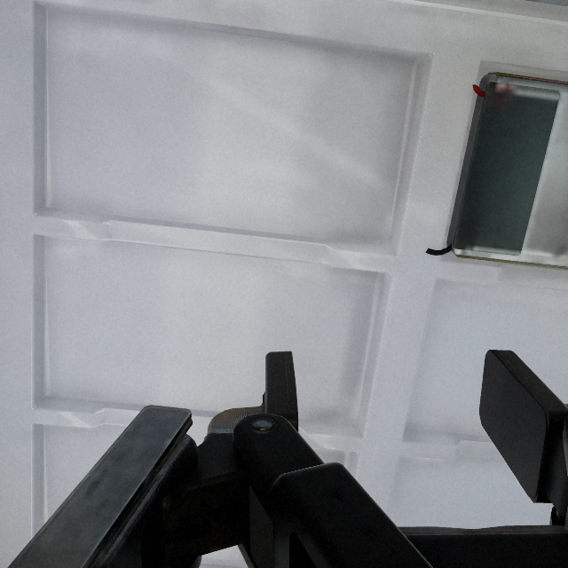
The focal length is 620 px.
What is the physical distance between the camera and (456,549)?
90mm

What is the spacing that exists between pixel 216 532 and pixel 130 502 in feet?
0.094

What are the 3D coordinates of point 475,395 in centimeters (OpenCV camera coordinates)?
(7.8, 4.5, 25.5)

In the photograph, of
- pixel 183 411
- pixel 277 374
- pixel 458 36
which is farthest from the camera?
pixel 458 36

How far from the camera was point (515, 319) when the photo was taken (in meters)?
0.245

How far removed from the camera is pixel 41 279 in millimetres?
230

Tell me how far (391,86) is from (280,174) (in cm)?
4.9

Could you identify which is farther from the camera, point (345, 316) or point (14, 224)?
point (345, 316)

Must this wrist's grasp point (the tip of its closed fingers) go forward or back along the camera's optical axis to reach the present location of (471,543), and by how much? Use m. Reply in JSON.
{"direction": "back", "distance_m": 0.079}

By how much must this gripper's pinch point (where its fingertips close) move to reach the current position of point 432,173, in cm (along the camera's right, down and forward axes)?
(2.4, -6.4, 4.7)

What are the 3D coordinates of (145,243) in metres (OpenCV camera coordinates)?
(-0.050, -0.015, 0.227)

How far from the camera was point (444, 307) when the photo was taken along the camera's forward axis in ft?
0.794

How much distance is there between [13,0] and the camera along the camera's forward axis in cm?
19.6

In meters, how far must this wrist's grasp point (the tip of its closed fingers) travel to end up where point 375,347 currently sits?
0.071

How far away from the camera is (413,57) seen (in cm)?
21.2

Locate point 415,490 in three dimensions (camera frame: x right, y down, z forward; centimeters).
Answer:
(5.7, 8.9, 26.8)

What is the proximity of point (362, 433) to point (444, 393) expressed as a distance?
3.7cm

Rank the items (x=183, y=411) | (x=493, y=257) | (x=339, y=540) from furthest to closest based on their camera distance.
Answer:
(x=493, y=257) → (x=183, y=411) → (x=339, y=540)

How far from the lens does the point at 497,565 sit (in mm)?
87

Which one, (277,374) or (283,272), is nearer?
(277,374)

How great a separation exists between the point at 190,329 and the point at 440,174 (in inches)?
4.31

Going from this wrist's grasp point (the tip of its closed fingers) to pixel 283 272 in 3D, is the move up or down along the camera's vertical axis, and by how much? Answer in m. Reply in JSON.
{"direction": "up", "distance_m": 0.030}

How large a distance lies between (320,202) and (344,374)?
70mm

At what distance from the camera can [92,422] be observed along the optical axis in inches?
9.60

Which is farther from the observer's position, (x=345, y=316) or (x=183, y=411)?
(x=345, y=316)

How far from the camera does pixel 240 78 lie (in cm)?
21.3

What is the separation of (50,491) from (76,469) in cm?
1.6
